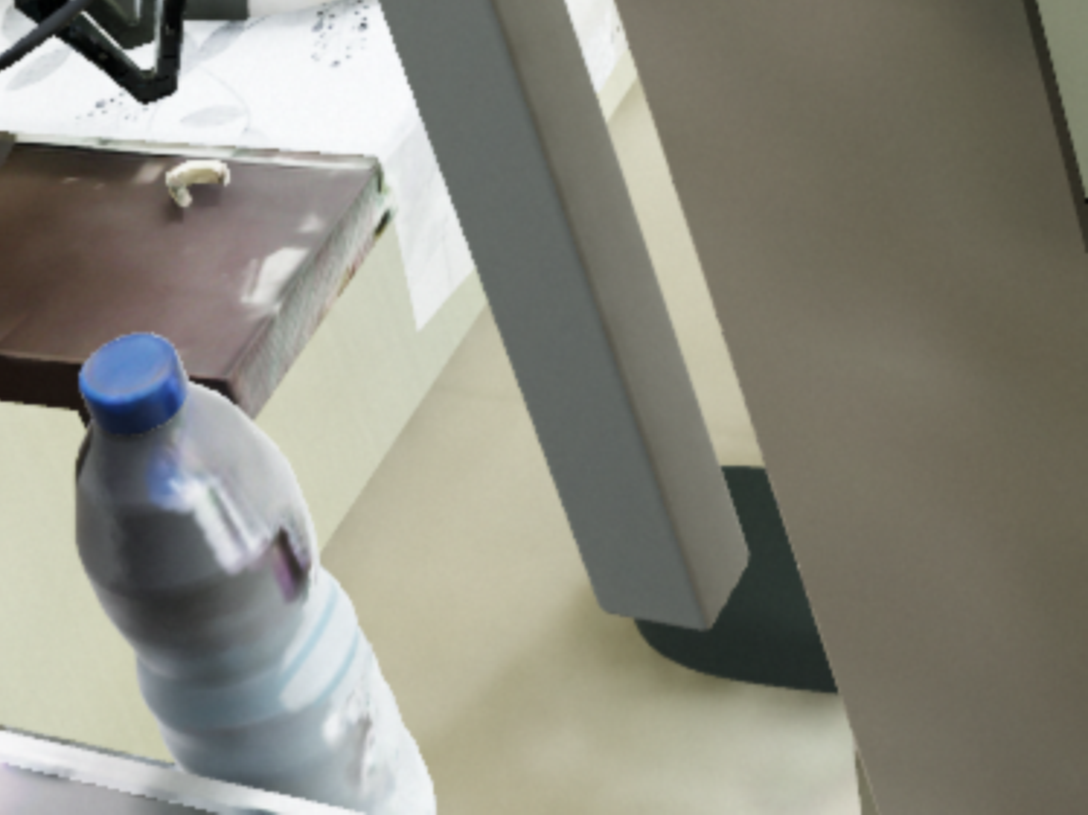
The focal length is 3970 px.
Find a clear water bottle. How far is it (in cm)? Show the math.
Location: (222, 662)
Edge pixels: (137, 673), (336, 583)
Size in pixels = sqrt((336 - 137)^2 + (673 - 583)^2) = 218 px
Physical size ≈ 7.8 cm
Depth = focal length * physical size / size in pixels = 3970 * 7.8 / 218 = 142.0 cm
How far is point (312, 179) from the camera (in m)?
1.471
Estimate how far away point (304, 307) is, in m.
1.433
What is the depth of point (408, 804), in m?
1.450
